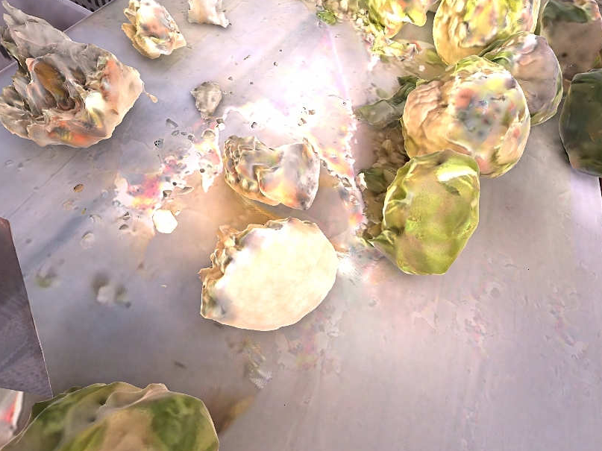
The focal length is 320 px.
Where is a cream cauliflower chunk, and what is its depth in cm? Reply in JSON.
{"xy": [262, 282], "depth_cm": 25.3}
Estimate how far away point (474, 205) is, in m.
0.351
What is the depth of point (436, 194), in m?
0.345
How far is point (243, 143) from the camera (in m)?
0.321
